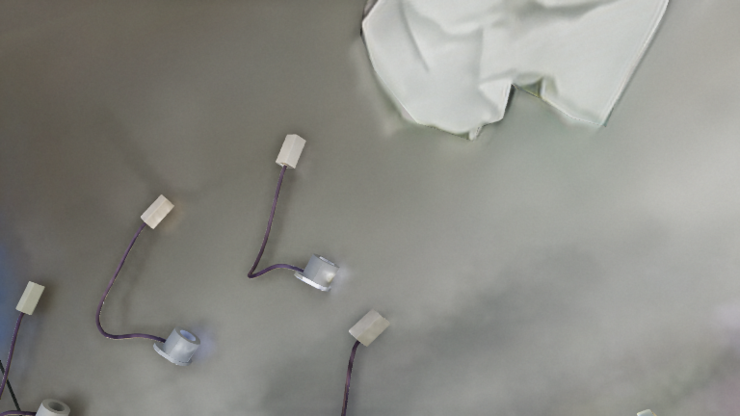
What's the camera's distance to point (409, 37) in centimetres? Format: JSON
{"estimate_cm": 54.8}

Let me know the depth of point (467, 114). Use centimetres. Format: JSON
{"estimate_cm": 53.8}

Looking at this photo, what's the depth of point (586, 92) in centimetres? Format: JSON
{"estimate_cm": 52.9}

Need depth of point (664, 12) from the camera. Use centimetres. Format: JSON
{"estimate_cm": 52.5}

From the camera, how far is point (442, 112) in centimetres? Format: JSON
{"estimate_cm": 54.3}

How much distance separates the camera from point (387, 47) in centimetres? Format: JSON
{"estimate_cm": 55.5}

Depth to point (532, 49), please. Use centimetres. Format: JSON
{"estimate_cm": 52.3}

